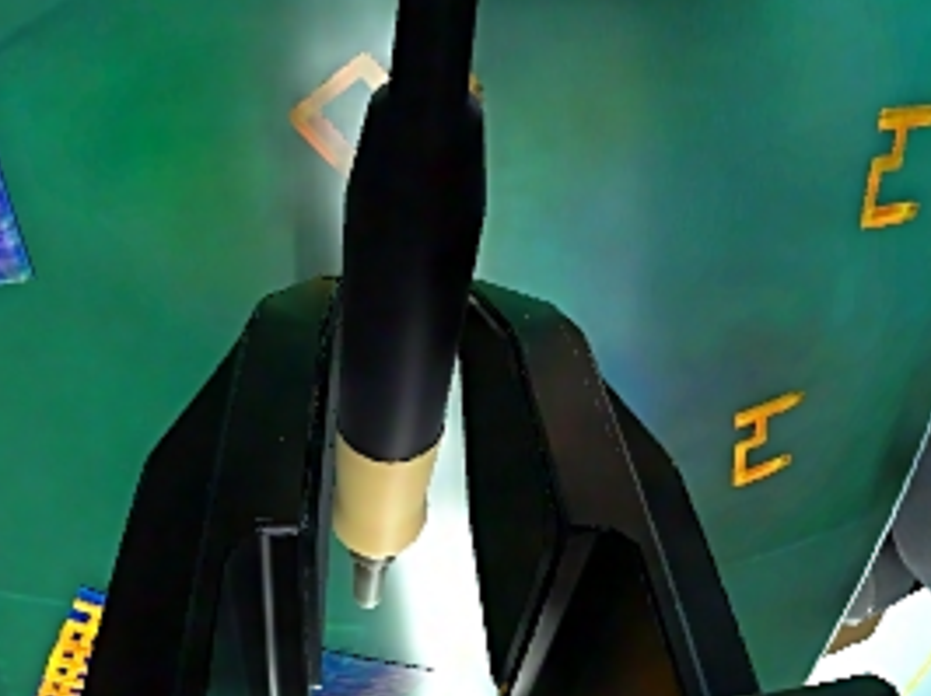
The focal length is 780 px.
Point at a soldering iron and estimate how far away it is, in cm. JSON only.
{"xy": [418, 211], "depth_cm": 7.5}
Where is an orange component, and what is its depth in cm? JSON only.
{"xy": [316, 138], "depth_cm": 15.8}
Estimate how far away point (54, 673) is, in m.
0.248
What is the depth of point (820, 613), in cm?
29.2
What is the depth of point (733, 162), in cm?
17.2
